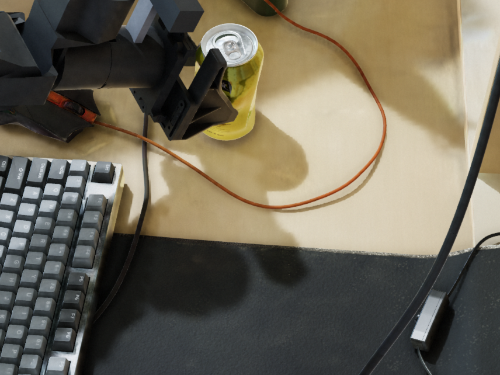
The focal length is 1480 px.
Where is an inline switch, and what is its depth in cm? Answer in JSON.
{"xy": [428, 325], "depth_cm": 132.6}
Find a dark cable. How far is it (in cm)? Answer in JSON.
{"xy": [143, 146], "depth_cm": 146.1}
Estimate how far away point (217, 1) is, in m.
1.59
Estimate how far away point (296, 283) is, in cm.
137.5
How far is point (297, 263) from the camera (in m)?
1.39
